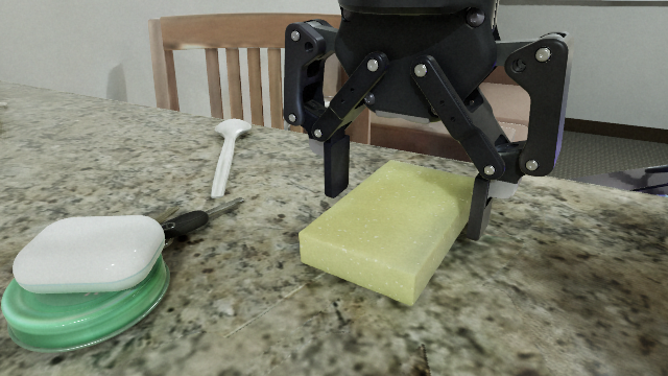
How far is the point at (143, 265) to the yellow sponge near (397, 262)? Approx. 4.6 inches.
Which is the more faraway one, the yellow sponge near (397, 262) or the wooden chair near (228, 37)? The wooden chair.
in the picture how much farther away the white plastic spoon near (238, 126) is than the point at (183, 297) Approx. 7.9 inches.
From this vantage point, how far off is the point at (470, 67)? Approx. 7.2 inches.
How far is the white rounded case near (57, 265) located from the white plastic spoon near (238, 126)? Approx. 9.9 inches.
camera to the white rounded case near (57, 265) distance pls Approx. 7.0 inches.
